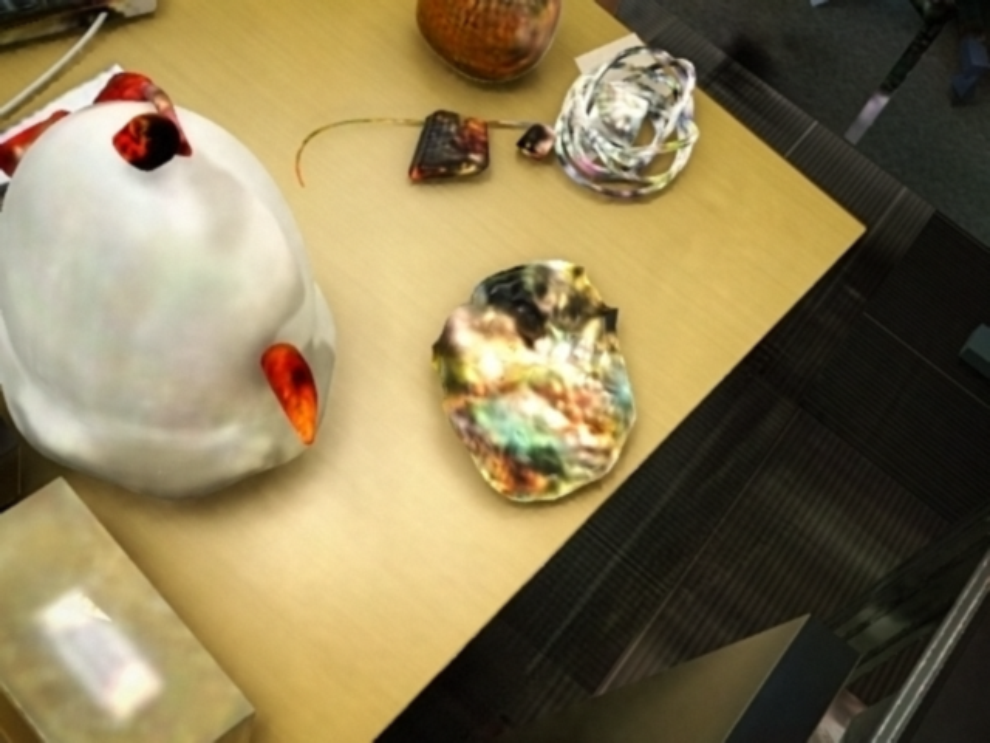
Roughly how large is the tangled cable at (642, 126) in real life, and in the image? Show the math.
True span ≈ 11.0 cm
Opposite edges: (566, 94), (691, 147)
Span in the image = √((691 - 566)² + (147 - 94)²) = 136 px
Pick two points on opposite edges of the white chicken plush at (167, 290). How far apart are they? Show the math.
True span ≈ 21.5 cm
Opposite edges: (167, 95), (167, 499)
Span in the image = 499 - 95 = 404 px
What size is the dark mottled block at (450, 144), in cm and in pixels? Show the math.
True span ≈ 5.4 cm
Opposite edges: (416, 144), (488, 144)
Span in the image = 488 - 416 = 72 px
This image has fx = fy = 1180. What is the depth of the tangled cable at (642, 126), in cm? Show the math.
Depth = focal length × true span / span in the image = 1180 × 11.0 / 136 = 95.4 cm
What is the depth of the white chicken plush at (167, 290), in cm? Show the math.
Depth = focal length × true span / span in the image = 1180 × 21.5 / 404 = 62.8 cm
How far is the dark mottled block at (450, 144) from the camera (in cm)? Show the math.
Depth = focal length × true span / span in the image = 1180 × 5.4 / 72 = 88.5 cm
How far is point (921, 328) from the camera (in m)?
2.02
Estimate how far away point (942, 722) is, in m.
0.67
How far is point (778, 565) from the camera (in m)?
1.69
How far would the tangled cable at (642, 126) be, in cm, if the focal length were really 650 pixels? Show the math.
Depth = focal length × true span / span in the image = 650 × 11.0 / 136 = 52.6 cm
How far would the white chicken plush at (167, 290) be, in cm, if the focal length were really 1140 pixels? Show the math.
Depth = focal length × true span / span in the image = 1140 × 21.5 / 404 = 60.7 cm
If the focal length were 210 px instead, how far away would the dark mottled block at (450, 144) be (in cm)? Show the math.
Depth = focal length × true span / span in the image = 210 × 5.4 / 72 = 15.8 cm
